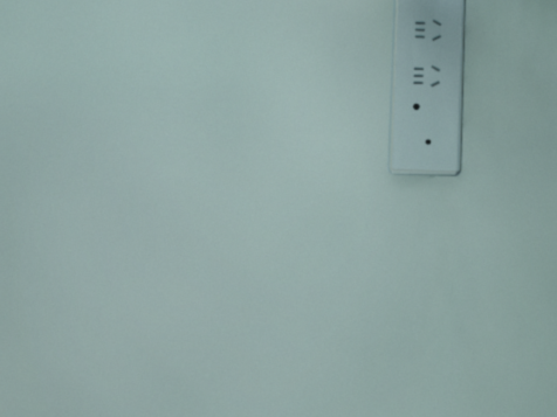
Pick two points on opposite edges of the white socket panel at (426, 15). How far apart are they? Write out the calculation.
Real span ≈ 6.1 cm
Opposite edges: (393, 15), (465, 17)
Span in pixels = √((465 - 393)² + (17 - 15)²) = 72 px
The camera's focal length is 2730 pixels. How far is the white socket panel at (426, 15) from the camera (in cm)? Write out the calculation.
Depth = focal length × real span / span in pixels = 2730 × 6.1 / 72 = 231.3 cm
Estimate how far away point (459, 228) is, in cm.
222.8
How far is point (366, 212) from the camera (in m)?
2.234
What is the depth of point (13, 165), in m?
2.254
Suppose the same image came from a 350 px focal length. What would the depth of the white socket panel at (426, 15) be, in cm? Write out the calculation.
Depth = focal length × real span / span in pixels = 350 × 6.1 / 72 = 29.7 cm
